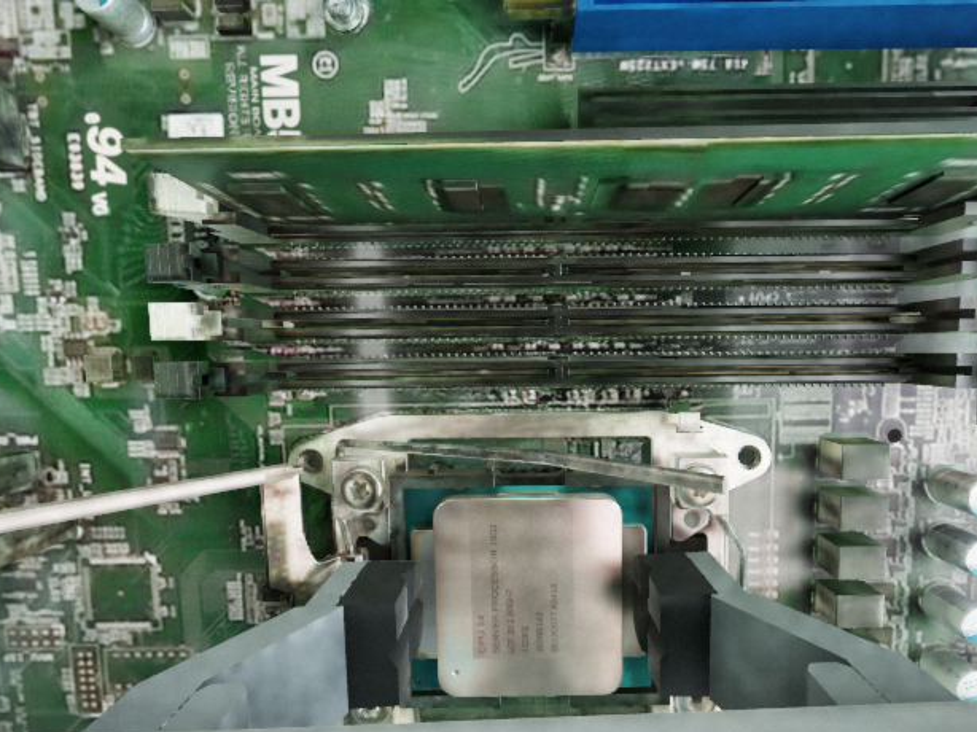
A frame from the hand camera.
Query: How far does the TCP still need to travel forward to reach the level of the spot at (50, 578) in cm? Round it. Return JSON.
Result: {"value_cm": 1}
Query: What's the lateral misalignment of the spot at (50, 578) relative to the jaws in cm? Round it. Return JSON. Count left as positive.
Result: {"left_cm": 11}
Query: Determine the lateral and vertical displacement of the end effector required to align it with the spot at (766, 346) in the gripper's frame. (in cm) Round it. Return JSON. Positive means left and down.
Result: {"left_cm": -5, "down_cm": -5}
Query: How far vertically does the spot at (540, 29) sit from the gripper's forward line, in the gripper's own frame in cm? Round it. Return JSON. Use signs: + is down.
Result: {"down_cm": -11}
